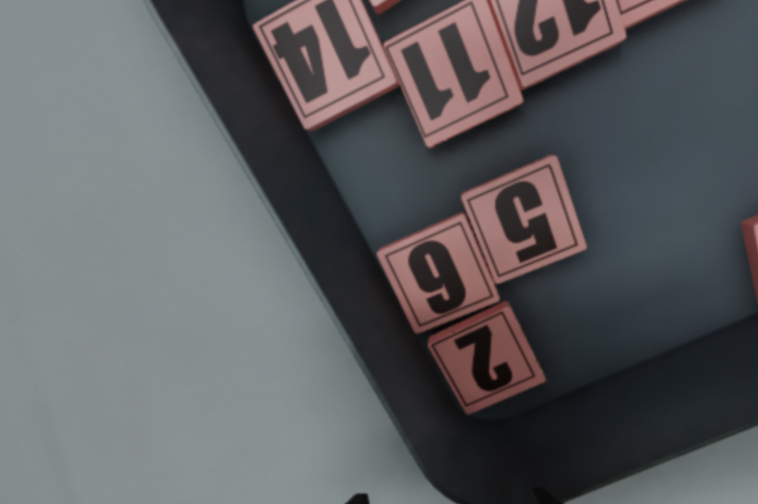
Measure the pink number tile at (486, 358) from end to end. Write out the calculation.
True size ≈ 3.0 cm
Edges: (446, 379), (526, 339)
Size in pixels = sqrt((526 - 446)^2 + (379 - 339)^2) = 89 px
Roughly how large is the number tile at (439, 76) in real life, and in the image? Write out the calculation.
True size ≈ 3.0 cm
Edges: (404, 92), (504, 49)
Size in pixels = sqrt((504 - 404)^2 + (92 - 49)^2) = 109 px
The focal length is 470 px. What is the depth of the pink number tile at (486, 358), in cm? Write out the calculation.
Distance from the camera = focal length * true size / size in pixels = 470 * 3.0 / 89 = 15.8 cm
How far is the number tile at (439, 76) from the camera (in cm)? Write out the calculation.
Distance from the camera = focal length * true size / size in pixels = 470 * 3.0 / 109 = 12.9 cm
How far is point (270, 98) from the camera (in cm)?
13.3
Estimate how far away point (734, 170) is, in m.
0.143
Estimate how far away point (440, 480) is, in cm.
13.7
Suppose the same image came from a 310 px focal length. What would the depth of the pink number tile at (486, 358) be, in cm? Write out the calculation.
Distance from the camera = focal length * true size / size in pixels = 310 * 3.0 / 89 = 10.4 cm
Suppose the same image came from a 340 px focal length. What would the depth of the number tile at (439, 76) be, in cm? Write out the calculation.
Distance from the camera = focal length * true size / size in pixels = 340 * 3.0 / 109 = 9.4 cm
